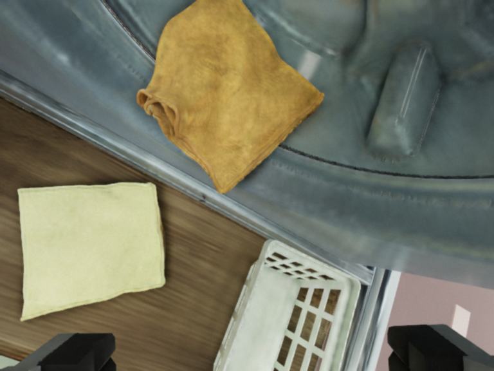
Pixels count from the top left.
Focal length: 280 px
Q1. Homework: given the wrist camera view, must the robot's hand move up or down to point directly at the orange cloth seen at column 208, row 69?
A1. Go up.

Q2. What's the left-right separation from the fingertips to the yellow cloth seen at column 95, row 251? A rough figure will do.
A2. 13 cm to the left, approximately.

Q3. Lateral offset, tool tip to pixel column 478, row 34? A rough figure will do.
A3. 12 cm to the right to line up with pixel column 478, row 34.

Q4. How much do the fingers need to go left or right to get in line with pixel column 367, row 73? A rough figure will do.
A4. About 8 cm to the right, I think.

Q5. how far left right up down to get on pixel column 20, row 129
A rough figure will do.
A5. The offset is 19 cm to the left and 10 cm up.

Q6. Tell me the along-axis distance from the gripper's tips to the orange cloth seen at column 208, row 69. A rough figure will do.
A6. Still 8 cm.

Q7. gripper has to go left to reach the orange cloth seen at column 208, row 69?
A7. Yes.

